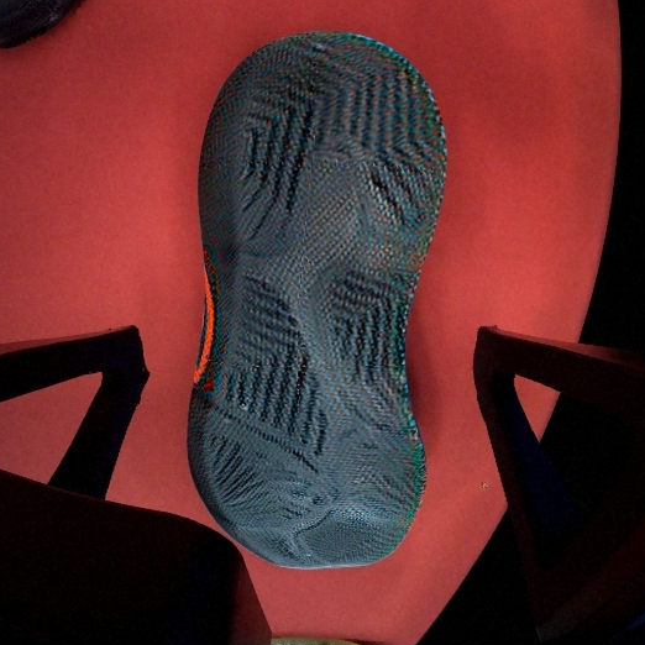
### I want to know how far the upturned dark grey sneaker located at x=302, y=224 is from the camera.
0.125 m

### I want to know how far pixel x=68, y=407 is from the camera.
0.164 m

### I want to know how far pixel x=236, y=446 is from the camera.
0.148 m

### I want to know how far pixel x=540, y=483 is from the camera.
0.068 m

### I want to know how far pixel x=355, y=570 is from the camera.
0.217 m

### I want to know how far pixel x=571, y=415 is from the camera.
0.191 m

